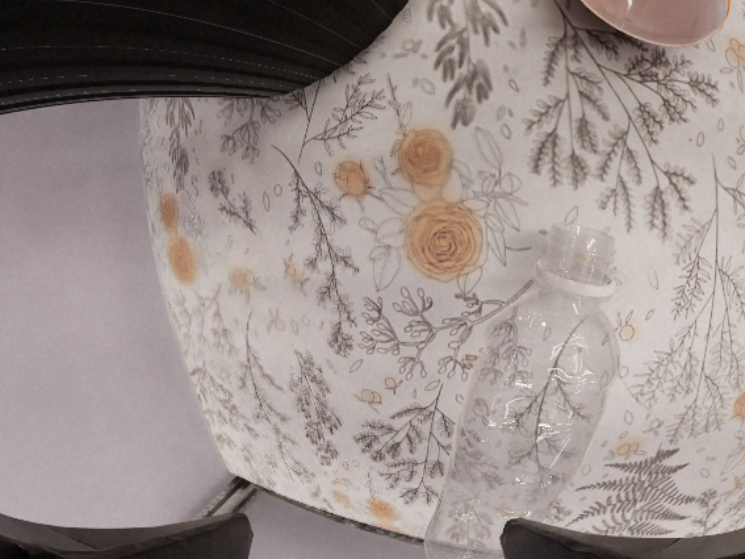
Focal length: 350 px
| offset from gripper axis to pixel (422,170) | Right by 23 millimetres, up by 96 millimetres |
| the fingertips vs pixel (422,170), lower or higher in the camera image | Lower |
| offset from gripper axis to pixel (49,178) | Left by 272 millimetres, up by 118 millimetres |
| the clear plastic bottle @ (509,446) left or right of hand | Right |
